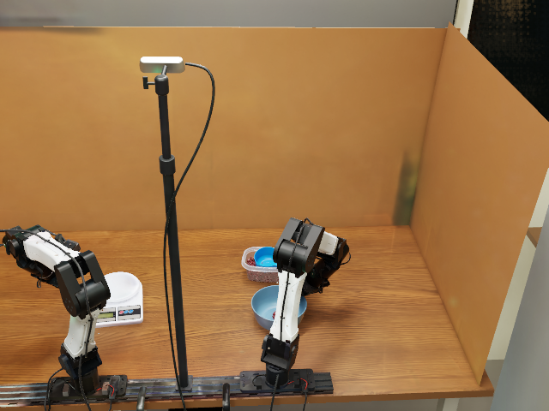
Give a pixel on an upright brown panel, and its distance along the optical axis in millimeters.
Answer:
(467, 253), 1897 millimeters

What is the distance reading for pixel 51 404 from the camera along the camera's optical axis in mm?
1724

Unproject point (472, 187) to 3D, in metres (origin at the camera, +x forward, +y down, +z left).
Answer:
(1.863, -0.049, -0.555)

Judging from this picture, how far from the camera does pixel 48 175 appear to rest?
2281 mm

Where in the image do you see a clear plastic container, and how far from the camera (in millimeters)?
(255, 269), 2125 millimeters

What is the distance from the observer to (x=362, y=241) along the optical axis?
2.393 metres

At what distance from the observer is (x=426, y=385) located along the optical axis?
1.813m

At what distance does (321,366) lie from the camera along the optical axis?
1863mm

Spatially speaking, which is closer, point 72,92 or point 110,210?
point 72,92

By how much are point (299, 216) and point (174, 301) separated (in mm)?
929

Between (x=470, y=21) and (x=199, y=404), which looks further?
(x=470, y=21)

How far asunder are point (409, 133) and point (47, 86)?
1.206 meters

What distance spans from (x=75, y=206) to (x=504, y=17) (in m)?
1.588

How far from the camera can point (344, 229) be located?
2.451 meters

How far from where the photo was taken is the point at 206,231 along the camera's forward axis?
2421 mm

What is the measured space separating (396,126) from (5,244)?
129.5 cm

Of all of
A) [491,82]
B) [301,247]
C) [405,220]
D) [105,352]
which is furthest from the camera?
[405,220]

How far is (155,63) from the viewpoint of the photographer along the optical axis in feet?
4.291

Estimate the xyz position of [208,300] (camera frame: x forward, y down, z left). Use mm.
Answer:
(2093, 302, 210)
